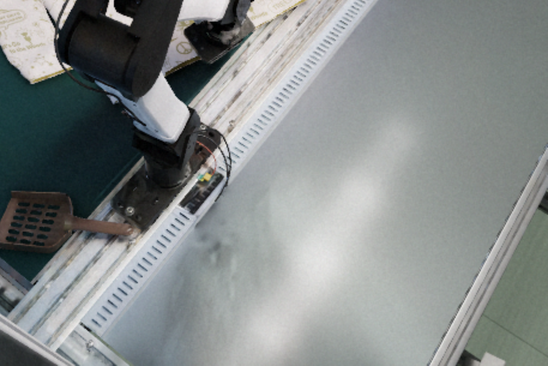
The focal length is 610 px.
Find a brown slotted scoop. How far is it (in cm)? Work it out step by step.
Pixel: (58, 237)
Edges: (0, 221), (130, 225)
Apparent size = √((130 - 0)² + (225 - 221)²) = 130 px
Physical size ≈ 20.3 cm
Distance from the camera = focal length · physical size / apparent size = 610 · 20.3 / 130 = 95.3 cm
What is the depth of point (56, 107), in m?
1.028
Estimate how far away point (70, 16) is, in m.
0.601
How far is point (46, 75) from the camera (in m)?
1.043
